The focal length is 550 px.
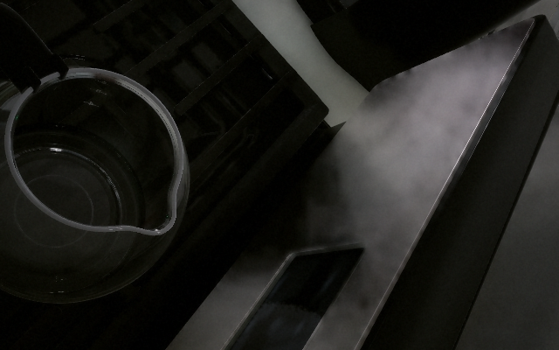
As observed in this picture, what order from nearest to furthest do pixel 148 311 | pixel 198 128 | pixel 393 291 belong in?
pixel 393 291
pixel 148 311
pixel 198 128

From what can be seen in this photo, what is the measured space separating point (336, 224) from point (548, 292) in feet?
0.518

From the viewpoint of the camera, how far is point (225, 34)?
61.2cm

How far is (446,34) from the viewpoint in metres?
0.598

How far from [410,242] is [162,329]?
258 millimetres

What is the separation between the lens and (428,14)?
1.925ft

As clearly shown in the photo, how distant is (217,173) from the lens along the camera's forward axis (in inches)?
21.78

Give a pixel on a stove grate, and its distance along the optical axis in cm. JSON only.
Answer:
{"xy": [239, 199], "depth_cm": 51.5}

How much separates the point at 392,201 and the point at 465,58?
0.180 metres

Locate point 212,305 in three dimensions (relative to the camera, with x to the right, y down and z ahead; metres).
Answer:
(-0.043, 0.085, 0.358)

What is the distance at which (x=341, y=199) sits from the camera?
36.7 cm

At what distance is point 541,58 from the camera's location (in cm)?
39.1

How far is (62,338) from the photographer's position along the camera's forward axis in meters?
0.431

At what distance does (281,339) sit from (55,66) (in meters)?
0.195

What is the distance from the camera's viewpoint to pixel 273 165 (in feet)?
1.800

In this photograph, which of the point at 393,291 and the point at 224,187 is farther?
the point at 224,187

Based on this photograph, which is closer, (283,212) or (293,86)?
(283,212)

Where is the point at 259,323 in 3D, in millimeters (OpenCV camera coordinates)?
(-11, 82, 305)
